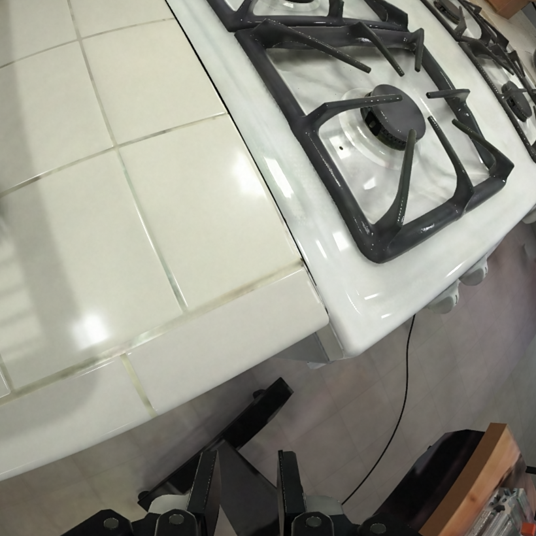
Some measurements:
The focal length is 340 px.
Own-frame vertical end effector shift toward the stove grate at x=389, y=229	up
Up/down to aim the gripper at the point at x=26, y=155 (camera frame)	up
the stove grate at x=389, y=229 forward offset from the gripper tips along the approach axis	4 inches
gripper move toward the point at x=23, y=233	left by 5 inches / up by 4 inches / forward by 2 inches
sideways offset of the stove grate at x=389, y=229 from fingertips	right by 4 inches
